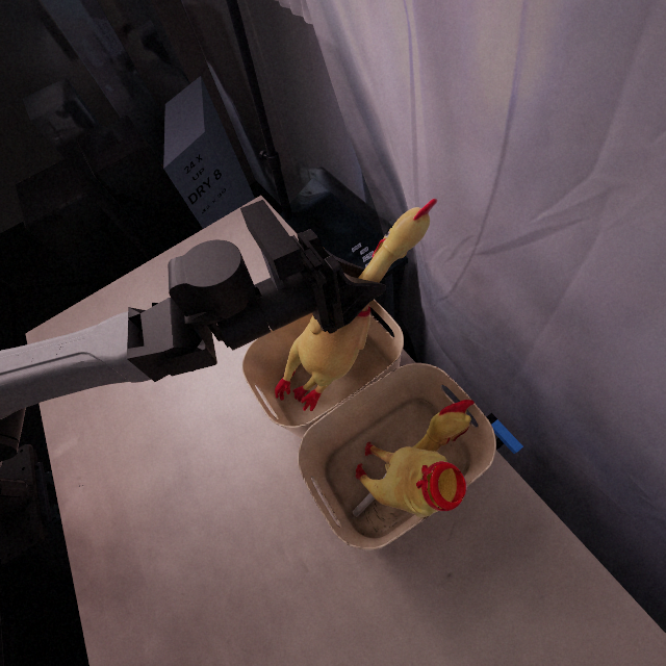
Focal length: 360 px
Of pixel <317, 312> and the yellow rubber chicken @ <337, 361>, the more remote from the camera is the yellow rubber chicken @ <337, 361>.
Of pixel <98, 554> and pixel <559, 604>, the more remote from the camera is pixel <98, 554>.
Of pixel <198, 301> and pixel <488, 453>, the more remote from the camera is pixel <488, 453>.
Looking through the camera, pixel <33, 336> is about 891 millimetres away.
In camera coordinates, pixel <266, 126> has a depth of 877 millimetres.
